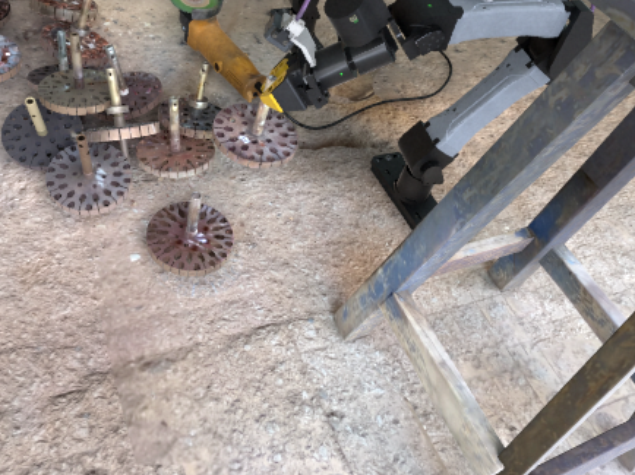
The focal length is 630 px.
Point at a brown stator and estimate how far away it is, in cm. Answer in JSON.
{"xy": [214, 243], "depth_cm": 100.1}
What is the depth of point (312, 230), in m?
1.099
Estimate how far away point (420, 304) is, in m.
1.036
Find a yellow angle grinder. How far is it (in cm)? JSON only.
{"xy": [217, 43], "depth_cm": 130.2}
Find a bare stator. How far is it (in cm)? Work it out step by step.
Location: (101, 176)
Edge pixels: (59, 207), (118, 149)
Size in pixels = √((118 − 59)² + (207 − 149)²) = 83 px
Actual size ≈ 14.2 cm
Distance from the camera = focal length × actual size ÷ size in pixels = 630 × 14.2 ÷ 83 = 107.8 cm
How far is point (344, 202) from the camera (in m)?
1.157
